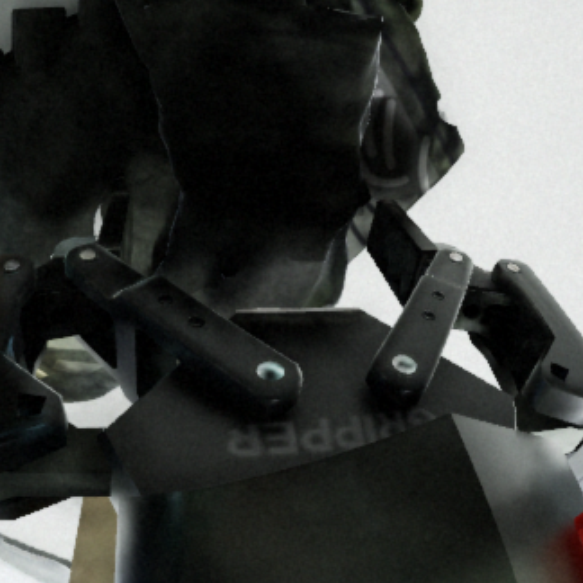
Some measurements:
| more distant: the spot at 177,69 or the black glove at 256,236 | black glove at 256,236 |
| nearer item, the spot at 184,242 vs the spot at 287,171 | spot at 287,171 |
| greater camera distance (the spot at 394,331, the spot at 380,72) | spot at 380,72 |
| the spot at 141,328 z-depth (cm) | 9.0 |
